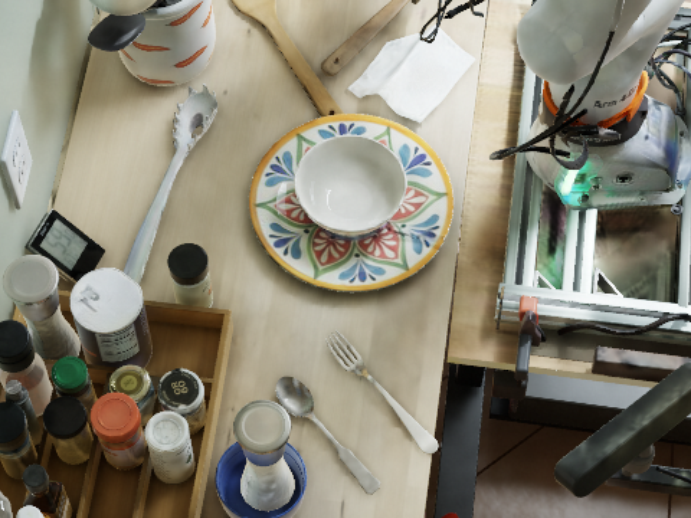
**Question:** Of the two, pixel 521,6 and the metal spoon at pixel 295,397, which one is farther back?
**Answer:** pixel 521,6

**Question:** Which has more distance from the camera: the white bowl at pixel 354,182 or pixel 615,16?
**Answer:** the white bowl at pixel 354,182

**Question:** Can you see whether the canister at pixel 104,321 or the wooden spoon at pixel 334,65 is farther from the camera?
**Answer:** the wooden spoon

